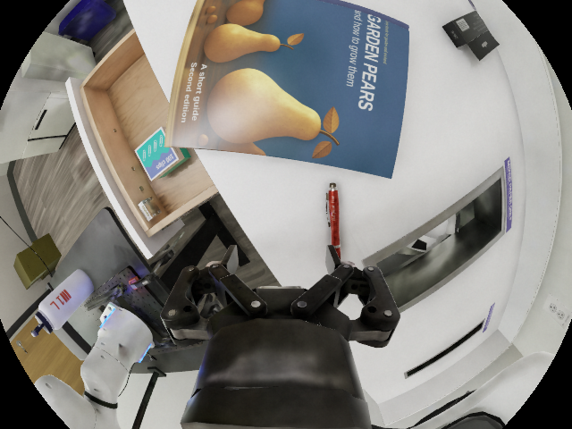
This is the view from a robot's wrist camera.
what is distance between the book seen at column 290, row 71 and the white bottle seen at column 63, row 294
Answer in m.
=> About 0.720m
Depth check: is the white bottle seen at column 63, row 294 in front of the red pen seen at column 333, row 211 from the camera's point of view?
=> No
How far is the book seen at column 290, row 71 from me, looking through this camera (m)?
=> About 0.162m
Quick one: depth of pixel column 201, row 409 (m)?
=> About 0.040m
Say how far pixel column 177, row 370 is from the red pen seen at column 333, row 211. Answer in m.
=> About 0.834m
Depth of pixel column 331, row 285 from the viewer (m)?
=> About 0.124m
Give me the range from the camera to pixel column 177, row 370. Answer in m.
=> About 0.572m
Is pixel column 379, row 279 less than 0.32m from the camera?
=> Yes
